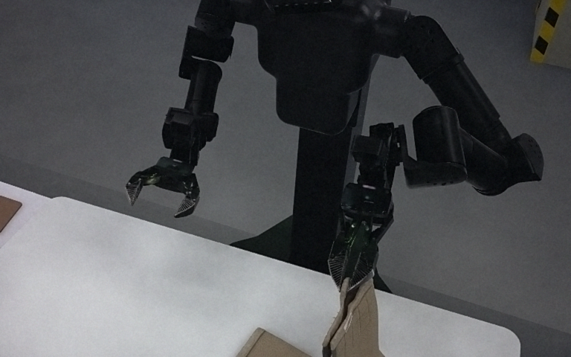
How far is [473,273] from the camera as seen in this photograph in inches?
97.05

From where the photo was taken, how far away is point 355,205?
963 millimetres

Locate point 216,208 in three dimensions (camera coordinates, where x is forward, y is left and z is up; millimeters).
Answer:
(2676, 309, -135)

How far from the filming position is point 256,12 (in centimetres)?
126.3

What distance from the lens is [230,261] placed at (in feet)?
4.673

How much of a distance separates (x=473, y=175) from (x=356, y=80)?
13.97 inches

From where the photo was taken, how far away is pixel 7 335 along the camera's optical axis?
1.239m

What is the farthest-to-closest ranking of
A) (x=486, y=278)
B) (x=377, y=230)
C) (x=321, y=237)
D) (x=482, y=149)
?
(x=486, y=278) → (x=321, y=237) → (x=482, y=149) → (x=377, y=230)

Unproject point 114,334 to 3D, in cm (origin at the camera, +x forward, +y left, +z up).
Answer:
(125.3, 35.9, -32.8)

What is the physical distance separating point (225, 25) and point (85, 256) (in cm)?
63.3

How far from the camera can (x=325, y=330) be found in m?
1.287

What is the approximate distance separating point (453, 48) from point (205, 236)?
1632mm

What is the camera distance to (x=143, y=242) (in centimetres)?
145.8

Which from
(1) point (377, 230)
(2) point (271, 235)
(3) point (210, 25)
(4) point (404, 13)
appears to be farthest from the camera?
(2) point (271, 235)

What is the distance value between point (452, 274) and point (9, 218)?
1.826m

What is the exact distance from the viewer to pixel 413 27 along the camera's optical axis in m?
1.160

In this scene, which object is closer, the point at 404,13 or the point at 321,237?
the point at 404,13

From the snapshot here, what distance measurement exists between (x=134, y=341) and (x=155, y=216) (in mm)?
1410

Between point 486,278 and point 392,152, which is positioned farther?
point 486,278

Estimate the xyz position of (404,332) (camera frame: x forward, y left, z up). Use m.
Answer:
(1.294, -0.259, -0.333)

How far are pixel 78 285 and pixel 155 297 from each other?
18.0cm

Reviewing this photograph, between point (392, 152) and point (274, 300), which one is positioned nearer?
point (392, 152)

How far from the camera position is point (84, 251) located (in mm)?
1427
